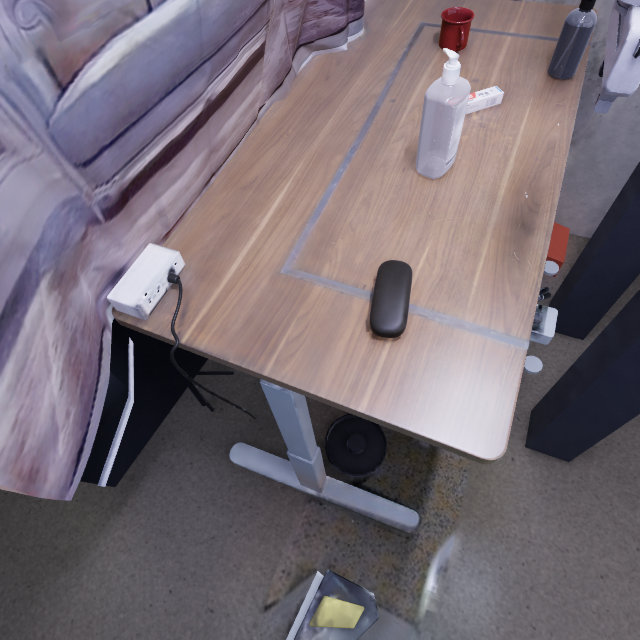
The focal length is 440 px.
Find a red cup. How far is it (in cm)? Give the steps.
Location: (455, 27)
Opposite edges: (441, 25), (469, 31)
Size in the image = sqrt((469 - 441)**2 + (31 - 25)**2) = 29 px
Real size ~ 8.2 cm
Depth = focal length * real size / size in the image = 440 * 8.2 / 29 = 124.4 cm
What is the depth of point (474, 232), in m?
0.898
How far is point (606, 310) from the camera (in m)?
1.550
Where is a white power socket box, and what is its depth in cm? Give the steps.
Location: (134, 302)
Opposite edges: (123, 312), (174, 250)
Size in the image = sqrt((174 - 123)**2 + (312 - 250)**2) = 80 px
Real size ~ 15.2 cm
Depth = focal length * real size / size in the image = 440 * 15.2 / 80 = 83.6 cm
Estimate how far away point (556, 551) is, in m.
1.342
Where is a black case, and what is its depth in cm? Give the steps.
Location: (390, 302)
Opposite edges: (373, 296), (409, 301)
Size in the image = sqrt((409 - 373)**2 + (301 - 296)**2) = 36 px
Real size ~ 6.5 cm
Depth = focal length * real size / size in the image = 440 * 6.5 / 36 = 79.4 cm
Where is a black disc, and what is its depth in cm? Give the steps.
Location: (361, 458)
Opposite edges: (326, 435), (384, 458)
Size in the image = sqrt((384 - 326)**2 + (458 - 435)**2) = 62 px
Real size ~ 20.6 cm
Depth = focal length * real size / size in the image = 440 * 20.6 / 62 = 146.2 cm
